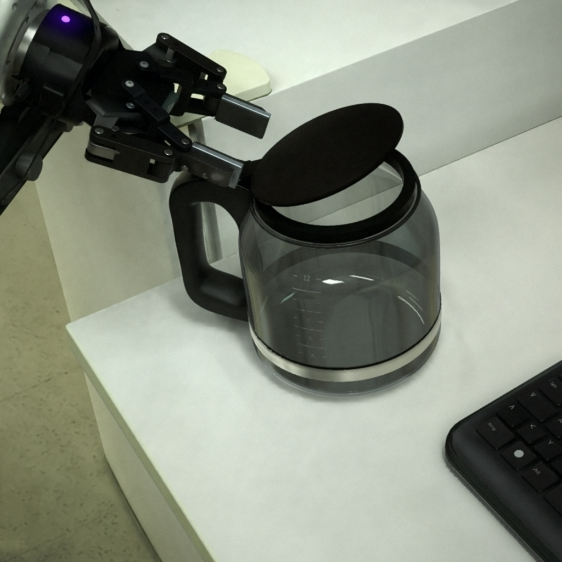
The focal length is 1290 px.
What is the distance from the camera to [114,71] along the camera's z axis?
3.000 feet

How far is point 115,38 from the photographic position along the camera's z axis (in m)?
0.92

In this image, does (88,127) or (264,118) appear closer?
(264,118)

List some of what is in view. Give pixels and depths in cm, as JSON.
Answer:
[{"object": "glass coffee carafe", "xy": [322, 285], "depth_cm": 89.3}]

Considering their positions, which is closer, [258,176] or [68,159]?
[258,176]

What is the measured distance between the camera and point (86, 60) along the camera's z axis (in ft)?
2.87

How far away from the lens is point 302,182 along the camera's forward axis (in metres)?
0.88

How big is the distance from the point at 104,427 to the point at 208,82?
3.007 feet

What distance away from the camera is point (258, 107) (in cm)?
94.2

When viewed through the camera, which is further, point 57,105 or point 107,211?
point 107,211

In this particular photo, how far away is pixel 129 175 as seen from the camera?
1.13 meters

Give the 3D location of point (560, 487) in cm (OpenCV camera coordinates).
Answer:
(18.7, 13.8, 86.2)

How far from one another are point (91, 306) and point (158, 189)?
44.3cm

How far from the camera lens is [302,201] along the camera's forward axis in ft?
2.84

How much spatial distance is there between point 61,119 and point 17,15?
89mm

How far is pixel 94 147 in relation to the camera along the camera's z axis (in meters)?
0.87

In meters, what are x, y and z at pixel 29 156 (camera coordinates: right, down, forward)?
(-0.184, -0.091, 0.943)

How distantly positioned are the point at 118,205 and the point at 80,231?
0.20 metres
